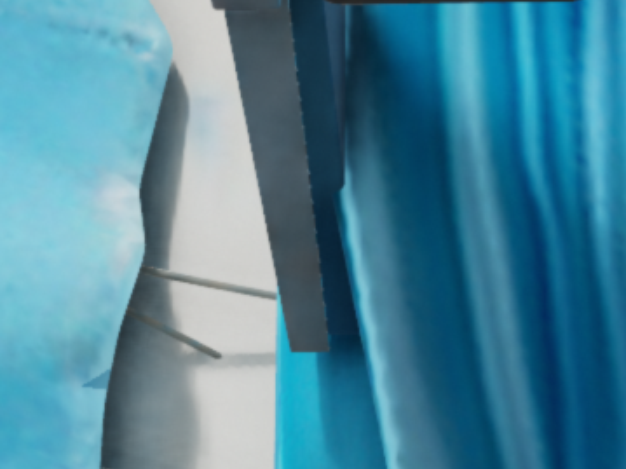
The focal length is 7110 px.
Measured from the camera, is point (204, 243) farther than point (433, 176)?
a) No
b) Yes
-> b
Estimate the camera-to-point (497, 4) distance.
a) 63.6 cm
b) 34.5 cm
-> a
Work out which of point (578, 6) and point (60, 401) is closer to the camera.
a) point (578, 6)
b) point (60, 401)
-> a
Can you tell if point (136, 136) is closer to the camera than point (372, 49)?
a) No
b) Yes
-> a
